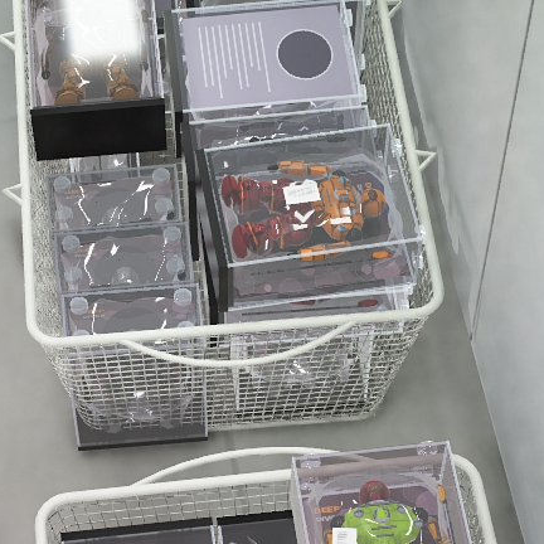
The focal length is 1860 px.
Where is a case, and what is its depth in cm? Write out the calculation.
Location: (90, 103)
Endpoints: (29, 80), (160, 73)
Size in the image = sqrt((160 - 29)^2 + (80 - 73)^2) = 131 px
Physical size ≈ 8.4 cm
Depth = focal length * physical size / size in the image = 1860 * 8.4 / 131 = 119.3 cm
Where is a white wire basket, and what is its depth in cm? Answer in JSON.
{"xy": [24, 160], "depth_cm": 115.3}
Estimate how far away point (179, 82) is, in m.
1.15
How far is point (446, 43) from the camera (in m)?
1.08
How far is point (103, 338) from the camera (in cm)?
107.4
